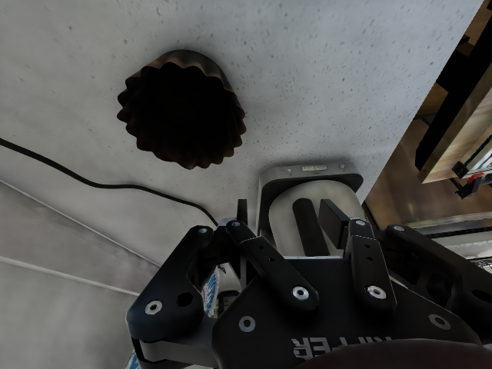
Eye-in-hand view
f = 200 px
<question>how far is the dark fluted cup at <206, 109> off the gripper centerline, left or right?
A) 7.8 cm right B) 7.8 cm left</question>
<answer>B</answer>
<question>What is the depth value of the dark fluted cup?
A) 93.9 cm B) 48.6 cm C) 25.2 cm D) 181.4 cm</question>
<answer>C</answer>
<question>Which way, and how far, should the hand shift sideways to be centered on the power cord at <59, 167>?
A) 26.0 cm left B) 26.0 cm right</question>
<answer>A</answer>
<question>Which ways, and how much each, should the gripper shift so its fingertips land on the surface at <9, 259>?
A) 40.0 cm left, 14.2 cm up, 11.1 cm forward B) 40.0 cm left, 14.2 cm down, 11.1 cm forward C) 40.0 cm right, 14.2 cm down, 11.1 cm forward D) 40.0 cm right, 14.2 cm up, 11.1 cm forward</question>
<answer>B</answer>
<question>How far apart are the jaw tips and the surface at <248, 192>?
A) 39.4 cm B) 23.8 cm</question>
<answer>B</answer>
<question>Please tell me the depth of the surface at <364, 69> as seen from the camera.
A) 23.0 cm B) 11.2 cm</question>
<answer>A</answer>
<question>left or right for the surface at <364, 69>
A) right B) left</question>
<answer>A</answer>
<question>how far ahead of the gripper tips is the power cord along its axis
A) 9.2 cm B) 4.2 cm</question>
<answer>A</answer>
